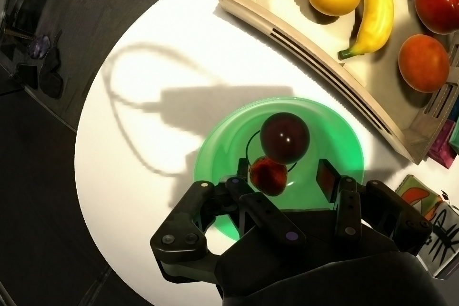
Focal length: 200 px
Q: Which way and how far, horizontally and vertically, to line the fingers up with the dark purple round fruit seen at (286, 135)? I need it in centimeters. Format: JSON Positive means right and up.
A: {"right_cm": 0.3, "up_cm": 2.4}
Q: Which way and how far, horizontally and vertically, to line the fingers up with the yellow banana seen at (374, 35)? I need it in centimeters. Format: JSON Use signs: + is right and up.
A: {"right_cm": 10.0, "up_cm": 13.0}
Q: Which way and how far, horizontally and vertically, to line the fingers up with the surface at (398, 148)? I need it in centimeters. Format: JSON Use signs: + is right and up.
A: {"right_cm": 17.1, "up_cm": 0.2}
Q: Which way and how far, horizontally and vertically, to line the fingers up with the round red fruit seen at (425, 22)? I need it in centimeters. Format: JSON Positive means right and up.
A: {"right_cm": 20.7, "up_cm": 17.9}
Q: Which way and how far, horizontally and vertically, to line the fingers up with the surface at (424, 45)? I need it in centimeters. Format: JSON Use signs: + is right and up.
A: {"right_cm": 15.9, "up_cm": 13.2}
Q: Which way and how far, horizontally and vertically, to line the fingers up with the surface at (226, 70)? I need it in centimeters. Format: JSON Use signs: + is right and up.
A: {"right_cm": -5.5, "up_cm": 8.1}
Q: With 7 cm more along my pointing direction, would I still be short of the yellow banana seen at (374, 35)? Format: JSON
A: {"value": false}
